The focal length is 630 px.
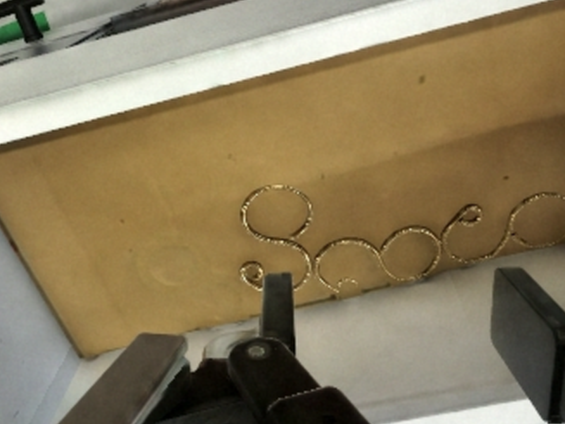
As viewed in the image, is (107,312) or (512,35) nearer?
(512,35)

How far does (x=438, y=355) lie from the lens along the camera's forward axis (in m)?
0.292

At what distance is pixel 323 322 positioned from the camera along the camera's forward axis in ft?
1.113

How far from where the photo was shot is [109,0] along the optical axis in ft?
2.456

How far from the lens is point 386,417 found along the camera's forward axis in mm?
263

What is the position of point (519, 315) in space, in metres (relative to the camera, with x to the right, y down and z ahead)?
(0.055, 0.024, 0.148)

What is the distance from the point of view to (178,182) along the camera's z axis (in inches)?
12.28

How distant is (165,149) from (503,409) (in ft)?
0.615

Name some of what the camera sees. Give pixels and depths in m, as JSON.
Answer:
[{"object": "wire hook", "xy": [505, 237], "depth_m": 0.339}]

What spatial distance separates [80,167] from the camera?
30.7 centimetres

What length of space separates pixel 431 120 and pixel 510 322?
0.522 feet

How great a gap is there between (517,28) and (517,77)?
23 mm

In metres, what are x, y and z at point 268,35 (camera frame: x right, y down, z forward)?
(-0.005, -0.059, 0.210)

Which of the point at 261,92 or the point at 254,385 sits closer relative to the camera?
the point at 254,385

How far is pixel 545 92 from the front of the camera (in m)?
0.288

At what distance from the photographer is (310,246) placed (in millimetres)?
335

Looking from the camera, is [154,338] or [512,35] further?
[512,35]

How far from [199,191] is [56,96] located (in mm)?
107
